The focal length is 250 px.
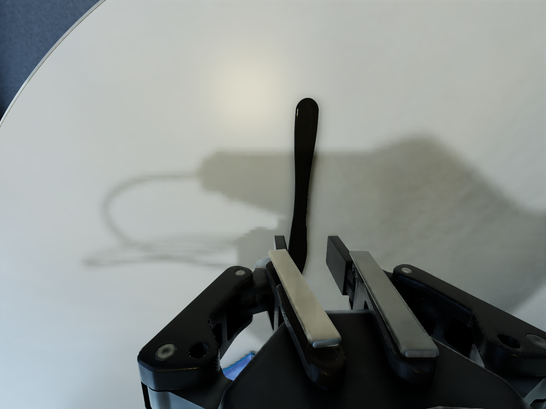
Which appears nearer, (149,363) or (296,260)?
(149,363)

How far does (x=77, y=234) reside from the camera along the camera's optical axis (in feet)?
0.767

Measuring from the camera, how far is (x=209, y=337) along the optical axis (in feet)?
0.260

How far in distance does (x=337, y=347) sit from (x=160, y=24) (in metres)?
0.237

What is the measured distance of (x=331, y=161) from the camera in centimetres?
22.1

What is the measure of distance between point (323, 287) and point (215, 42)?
245mm

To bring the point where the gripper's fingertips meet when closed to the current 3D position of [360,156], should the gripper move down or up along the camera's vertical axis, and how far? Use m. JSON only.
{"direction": "up", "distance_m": 0.074}

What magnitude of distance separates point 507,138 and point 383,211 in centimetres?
12.3

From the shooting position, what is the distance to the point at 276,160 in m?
0.219

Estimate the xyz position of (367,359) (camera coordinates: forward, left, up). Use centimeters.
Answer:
(7.5, -2.9, -4.8)

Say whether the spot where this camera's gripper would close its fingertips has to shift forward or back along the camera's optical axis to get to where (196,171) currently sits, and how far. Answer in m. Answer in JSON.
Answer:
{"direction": "forward", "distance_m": 0.048}

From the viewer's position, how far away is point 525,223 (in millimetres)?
243

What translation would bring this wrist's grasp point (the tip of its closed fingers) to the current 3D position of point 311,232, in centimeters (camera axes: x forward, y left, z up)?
(6.8, -1.5, 0.3)

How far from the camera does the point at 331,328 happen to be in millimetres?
73

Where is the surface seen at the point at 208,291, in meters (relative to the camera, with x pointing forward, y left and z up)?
(0.102, 0.027, -0.036)

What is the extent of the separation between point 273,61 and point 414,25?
0.372 ft

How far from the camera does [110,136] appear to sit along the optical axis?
0.210 m

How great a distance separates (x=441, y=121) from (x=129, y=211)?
0.290 meters

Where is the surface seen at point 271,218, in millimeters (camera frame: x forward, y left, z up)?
(235, 2, -14)

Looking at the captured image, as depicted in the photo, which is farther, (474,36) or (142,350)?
(474,36)

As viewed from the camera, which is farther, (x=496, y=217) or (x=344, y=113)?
(x=496, y=217)

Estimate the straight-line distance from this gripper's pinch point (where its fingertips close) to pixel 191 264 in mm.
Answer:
131

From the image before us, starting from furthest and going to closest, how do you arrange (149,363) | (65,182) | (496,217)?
(496,217) > (65,182) > (149,363)

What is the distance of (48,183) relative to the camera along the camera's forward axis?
0.721 feet

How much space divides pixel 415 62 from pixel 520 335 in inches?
7.89

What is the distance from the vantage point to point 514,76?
204 millimetres

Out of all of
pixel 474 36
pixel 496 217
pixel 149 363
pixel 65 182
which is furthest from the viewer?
pixel 496 217
